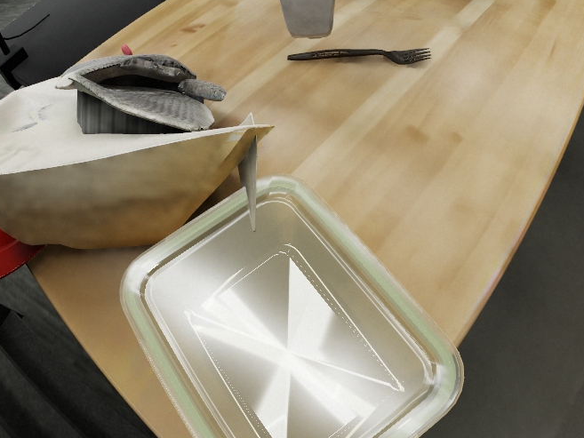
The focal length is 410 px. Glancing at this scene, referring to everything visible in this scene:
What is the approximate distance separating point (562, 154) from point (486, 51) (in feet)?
0.55

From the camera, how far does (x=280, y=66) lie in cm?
45.3

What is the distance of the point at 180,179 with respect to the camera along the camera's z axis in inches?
10.62

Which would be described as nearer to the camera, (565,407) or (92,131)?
(92,131)

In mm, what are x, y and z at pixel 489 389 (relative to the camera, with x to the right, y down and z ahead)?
(622, 527, 1113)

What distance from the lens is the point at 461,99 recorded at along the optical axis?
0.40 meters

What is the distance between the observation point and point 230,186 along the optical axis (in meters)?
0.37

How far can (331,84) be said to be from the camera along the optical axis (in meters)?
0.43

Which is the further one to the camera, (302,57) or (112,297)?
(302,57)

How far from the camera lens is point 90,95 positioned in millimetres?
281

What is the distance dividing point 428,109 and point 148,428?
124.6 cm

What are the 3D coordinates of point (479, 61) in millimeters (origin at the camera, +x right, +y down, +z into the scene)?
(225, -189, 435)

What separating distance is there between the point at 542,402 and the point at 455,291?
45.13 inches

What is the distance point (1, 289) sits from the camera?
4.794 ft

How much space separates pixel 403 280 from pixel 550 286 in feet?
4.14

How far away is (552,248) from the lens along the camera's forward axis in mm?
1315
